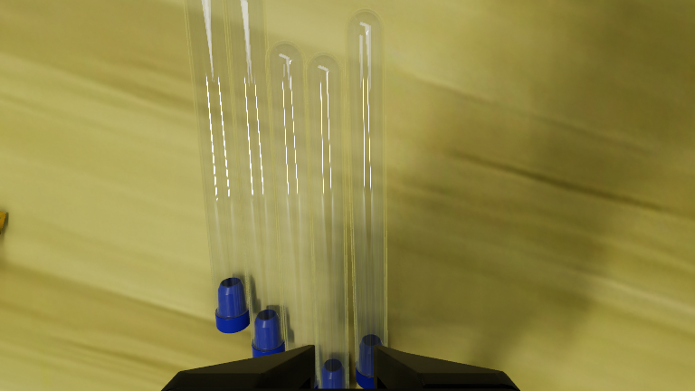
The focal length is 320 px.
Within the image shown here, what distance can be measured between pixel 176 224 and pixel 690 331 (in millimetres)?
249

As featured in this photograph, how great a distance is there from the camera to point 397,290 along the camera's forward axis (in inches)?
6.13

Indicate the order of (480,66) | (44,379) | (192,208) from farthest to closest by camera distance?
(44,379) → (192,208) → (480,66)

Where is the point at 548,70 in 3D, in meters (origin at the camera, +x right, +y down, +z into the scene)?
(0.080, -0.050, 0.128)

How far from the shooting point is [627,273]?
147 mm

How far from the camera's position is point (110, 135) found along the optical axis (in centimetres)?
14.4

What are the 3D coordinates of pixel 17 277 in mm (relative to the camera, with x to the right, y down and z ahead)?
(-170, 42, 166)

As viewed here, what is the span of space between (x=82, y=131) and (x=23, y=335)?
0.123m

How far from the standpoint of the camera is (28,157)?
0.149m

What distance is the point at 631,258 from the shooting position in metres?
0.145

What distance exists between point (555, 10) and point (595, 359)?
162mm

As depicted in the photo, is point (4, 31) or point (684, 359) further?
point (684, 359)

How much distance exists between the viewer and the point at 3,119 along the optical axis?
0.145 meters

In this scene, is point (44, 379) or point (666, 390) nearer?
point (666, 390)

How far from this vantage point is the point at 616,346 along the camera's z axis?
0.515ft

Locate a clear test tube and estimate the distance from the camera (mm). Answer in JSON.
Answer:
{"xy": [366, 237], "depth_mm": 133}

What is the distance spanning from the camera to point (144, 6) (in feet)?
0.427

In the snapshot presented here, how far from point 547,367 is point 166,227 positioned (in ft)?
0.659
